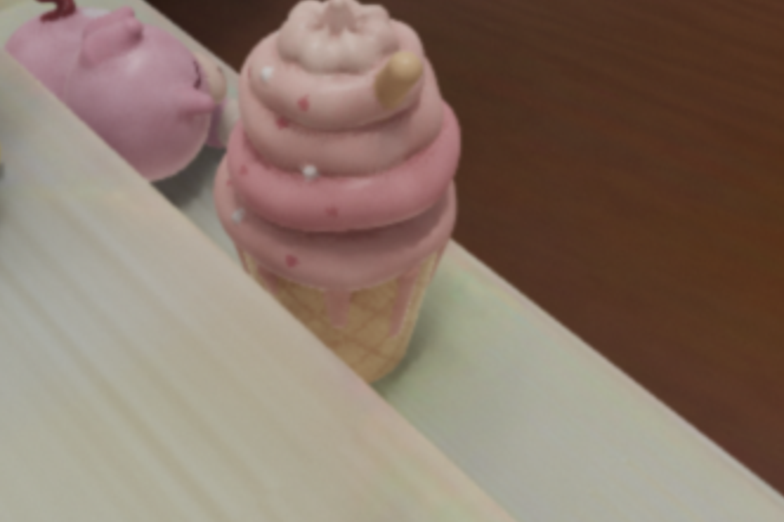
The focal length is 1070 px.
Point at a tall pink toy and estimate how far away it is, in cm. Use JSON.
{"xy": [379, 164], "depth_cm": 14.7}
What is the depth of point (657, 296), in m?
0.273
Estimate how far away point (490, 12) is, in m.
0.367
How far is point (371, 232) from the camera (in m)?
0.158
